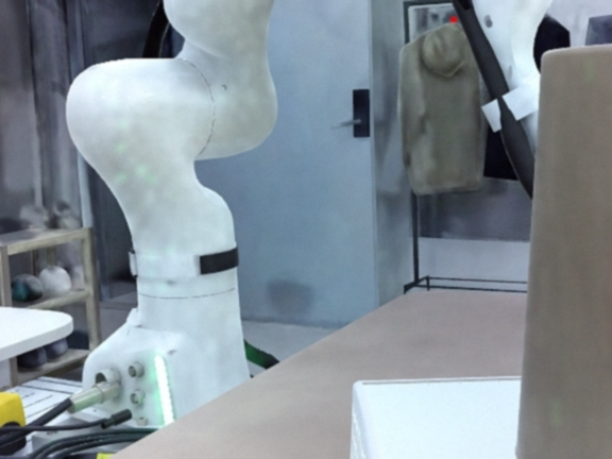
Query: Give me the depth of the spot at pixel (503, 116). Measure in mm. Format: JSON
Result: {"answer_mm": 778}
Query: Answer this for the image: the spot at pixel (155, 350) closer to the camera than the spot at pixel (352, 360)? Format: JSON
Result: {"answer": false}
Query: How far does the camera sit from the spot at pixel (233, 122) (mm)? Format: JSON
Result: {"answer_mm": 990}
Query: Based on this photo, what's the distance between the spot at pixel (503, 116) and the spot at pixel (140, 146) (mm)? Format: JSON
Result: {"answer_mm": 346}
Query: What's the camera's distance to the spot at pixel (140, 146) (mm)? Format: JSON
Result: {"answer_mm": 901}
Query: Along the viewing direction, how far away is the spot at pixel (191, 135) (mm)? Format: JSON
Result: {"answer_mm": 945}
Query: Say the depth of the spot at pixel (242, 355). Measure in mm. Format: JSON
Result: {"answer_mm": 1026}
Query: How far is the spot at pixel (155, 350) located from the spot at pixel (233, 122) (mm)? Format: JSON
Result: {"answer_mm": 253}
